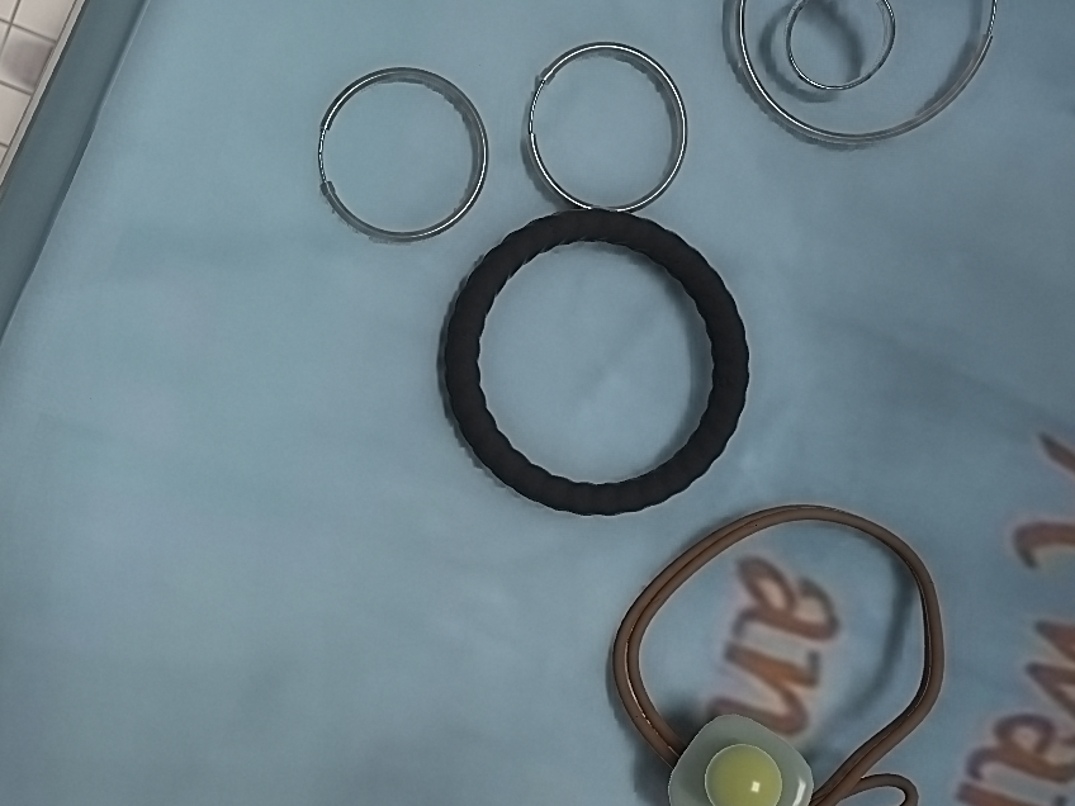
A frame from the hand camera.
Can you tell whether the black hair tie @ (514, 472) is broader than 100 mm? no
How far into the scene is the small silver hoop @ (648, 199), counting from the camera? around 221 mm
